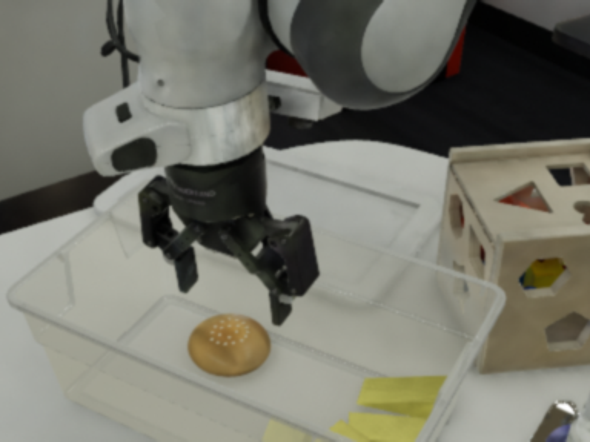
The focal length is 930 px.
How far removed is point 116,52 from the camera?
84.07 inches

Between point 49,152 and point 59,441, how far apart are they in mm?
1524

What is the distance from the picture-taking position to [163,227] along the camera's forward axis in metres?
0.77

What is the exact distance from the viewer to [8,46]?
1976 mm

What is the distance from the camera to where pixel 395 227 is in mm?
960

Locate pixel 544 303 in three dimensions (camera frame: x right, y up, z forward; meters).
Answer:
(0.200, -0.066, 0.757)

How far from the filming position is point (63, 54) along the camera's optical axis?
6.759 ft

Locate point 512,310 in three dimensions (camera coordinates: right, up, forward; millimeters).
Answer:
(174, -72, 756)

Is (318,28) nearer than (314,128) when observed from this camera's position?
Yes

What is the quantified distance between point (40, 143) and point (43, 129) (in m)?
0.04

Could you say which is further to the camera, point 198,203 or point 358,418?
point 358,418

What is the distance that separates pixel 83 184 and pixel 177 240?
158.2 centimetres

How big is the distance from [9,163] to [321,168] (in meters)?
1.27

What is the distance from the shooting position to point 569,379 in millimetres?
791

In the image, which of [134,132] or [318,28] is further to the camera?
[134,132]

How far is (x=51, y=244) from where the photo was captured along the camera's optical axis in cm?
94.0

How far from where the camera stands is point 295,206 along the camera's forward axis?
990 mm
